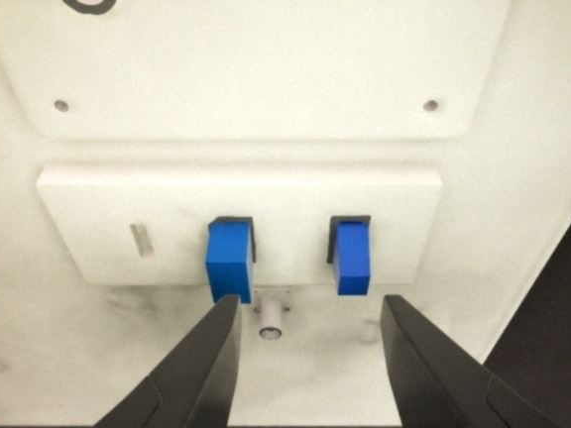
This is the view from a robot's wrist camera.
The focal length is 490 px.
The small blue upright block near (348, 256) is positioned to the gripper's right.
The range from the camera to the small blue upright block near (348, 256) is 143 millimeters.
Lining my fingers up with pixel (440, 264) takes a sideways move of 50 millimeters right.
